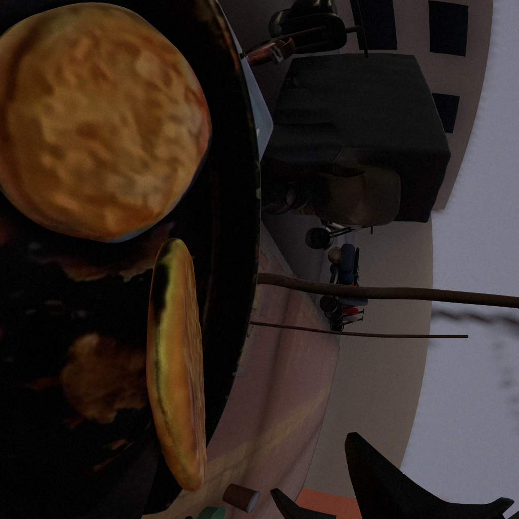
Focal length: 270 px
claw alignment to the golden pancake near (170, 353): 1 inch to the left and 2 inches up
L/R of pixel (173, 33) w.r.t. gripper: Left
pixel (80, 447) L/R of the jaws: Left
end effector approach distance pixel (150, 115): 4 inches
pixel (150, 115) in-plane end effector correction: 3 inches to the left and 7 inches up
Aim at pixel (80, 447) image vertical direction: Down
